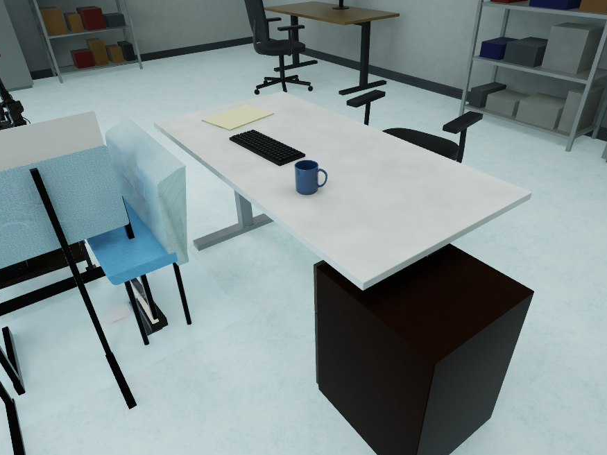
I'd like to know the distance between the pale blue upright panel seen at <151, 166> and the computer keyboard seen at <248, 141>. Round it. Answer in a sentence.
The direct distance between the pale blue upright panel seen at <151, 166> and the computer keyboard seen at <248, 141> works out to 0.4 m.

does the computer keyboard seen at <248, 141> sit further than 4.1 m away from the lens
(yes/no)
no

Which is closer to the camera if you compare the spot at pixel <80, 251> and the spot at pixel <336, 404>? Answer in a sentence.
The nearer to the camera, of the spot at pixel <80, 251> and the spot at pixel <336, 404>, is the spot at pixel <336, 404>.

